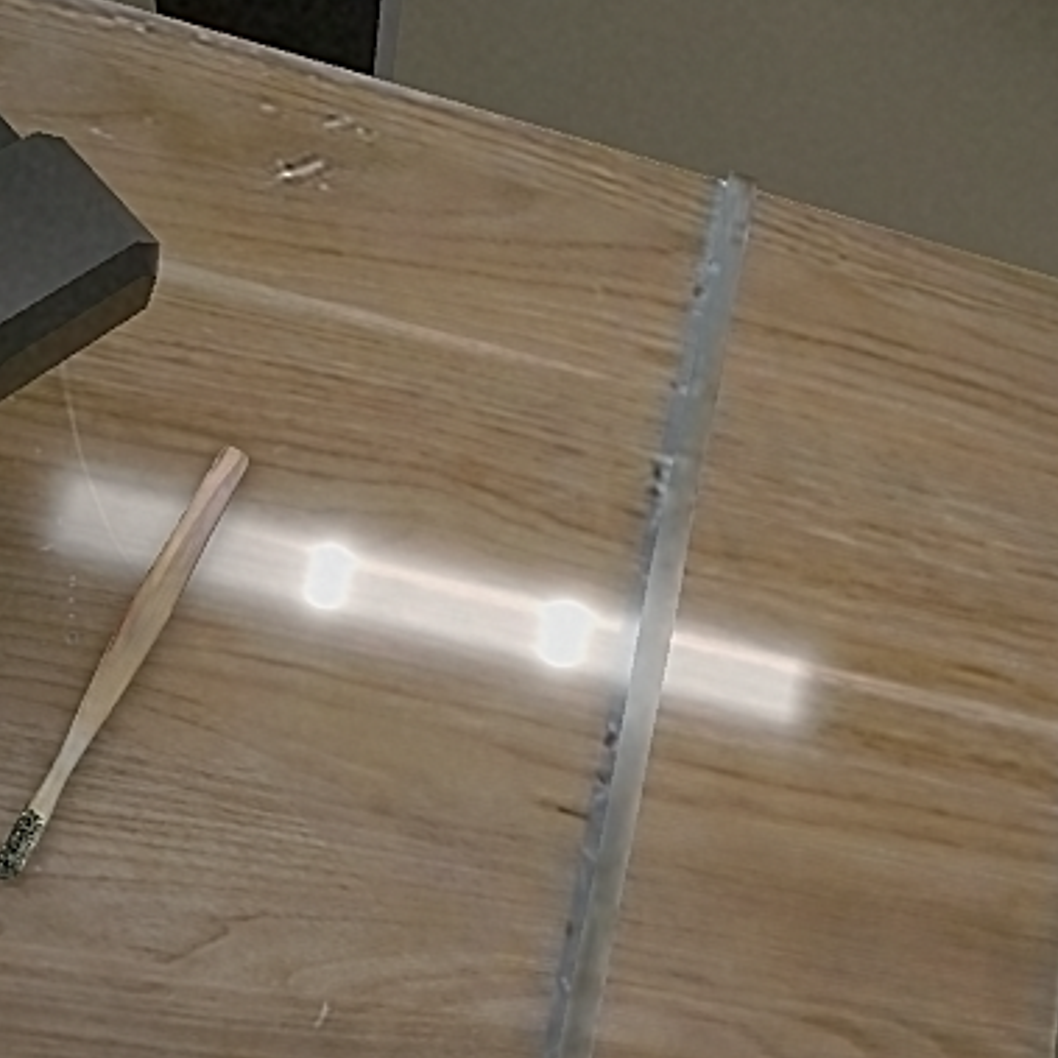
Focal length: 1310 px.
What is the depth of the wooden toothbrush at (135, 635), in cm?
50.6
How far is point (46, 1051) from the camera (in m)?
0.499
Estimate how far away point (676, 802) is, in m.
0.565
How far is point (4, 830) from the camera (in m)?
0.508
